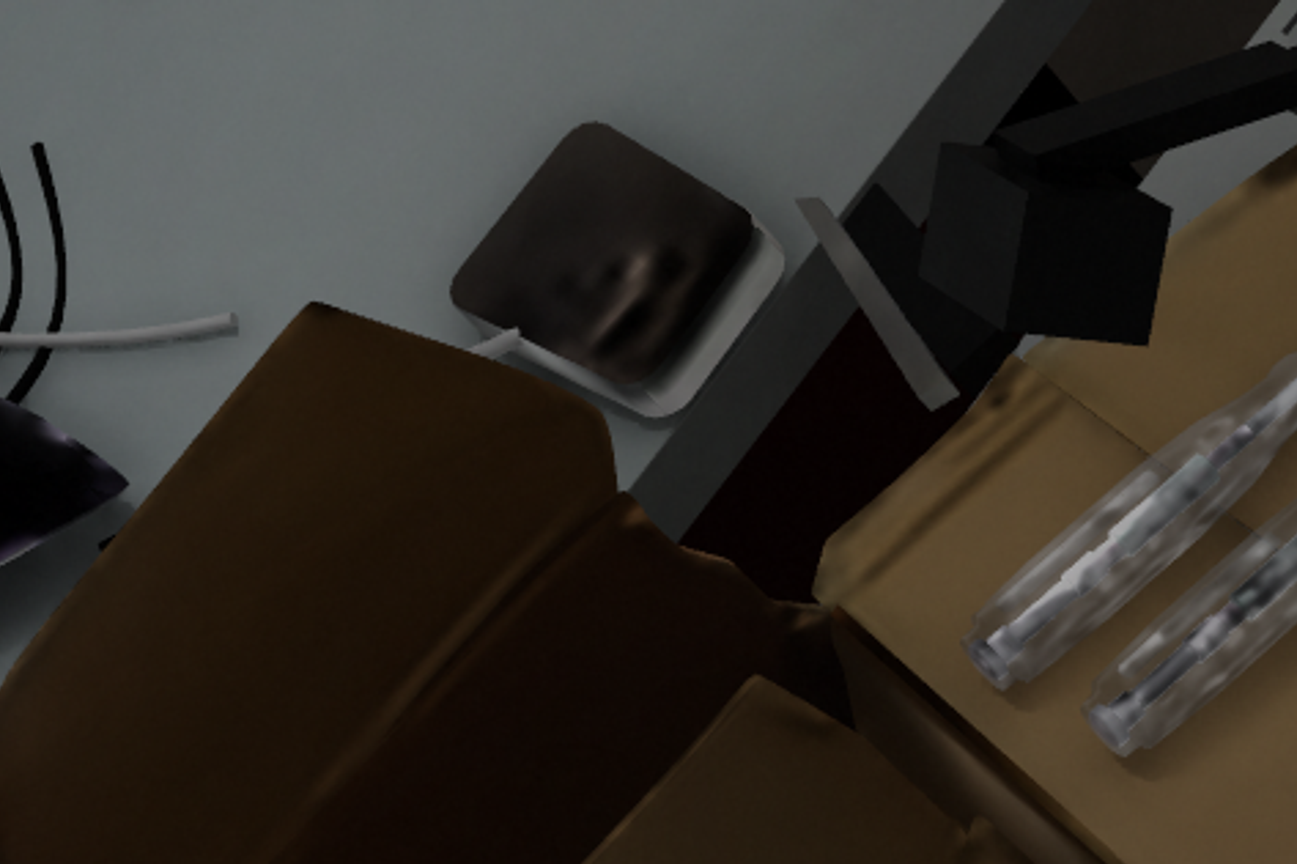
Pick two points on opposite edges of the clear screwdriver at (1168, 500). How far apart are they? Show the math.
Physical span ≈ 1.8 cm
Edge pixels: (1138, 466), (1200, 537)
Apparent span = √((1200 − 1138)² + (537 − 466)²) = 94 px
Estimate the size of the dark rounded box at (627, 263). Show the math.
Physical span ≈ 5.1 cm
Edge pixels: (549, 370), (691, 176)
Apparent span = √((691 − 549)² + (370 − 176)²) = 240 px
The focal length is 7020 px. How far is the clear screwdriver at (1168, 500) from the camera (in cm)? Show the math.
Distance = focal length × physical span / apparent span = 7020 × 1.8 / 94 = 134.4 cm
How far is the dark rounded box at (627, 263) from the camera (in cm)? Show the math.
Distance = focal length × physical span / apparent span = 7020 × 5.1 / 240 = 149.2 cm
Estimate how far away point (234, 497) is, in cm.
126.8
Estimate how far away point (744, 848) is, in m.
1.20
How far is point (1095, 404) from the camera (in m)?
1.35
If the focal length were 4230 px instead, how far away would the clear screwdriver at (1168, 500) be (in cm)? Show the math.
Distance = focal length × physical span / apparent span = 4230 × 1.8 / 94 = 81.0 cm
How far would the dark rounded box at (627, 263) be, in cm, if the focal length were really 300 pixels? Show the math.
Distance = focal length × physical span / apparent span = 300 × 5.1 / 240 = 6.4 cm
